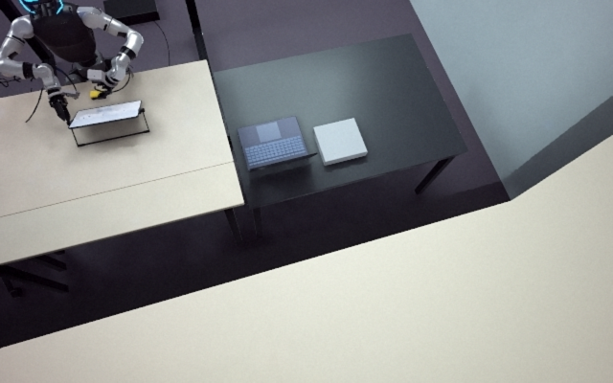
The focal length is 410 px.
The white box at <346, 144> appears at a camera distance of two hundred two centimetres.
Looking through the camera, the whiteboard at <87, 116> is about one hundred eighty-two centimetres away.
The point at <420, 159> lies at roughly two hundred seven centimetres from the camera.
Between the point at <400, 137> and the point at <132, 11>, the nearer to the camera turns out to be the point at <400, 137>.
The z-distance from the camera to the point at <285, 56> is three hundred five centimetres.
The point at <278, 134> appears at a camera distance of two hundred four centimetres.
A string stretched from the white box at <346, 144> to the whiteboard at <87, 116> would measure one hundred nineteen centimetres.
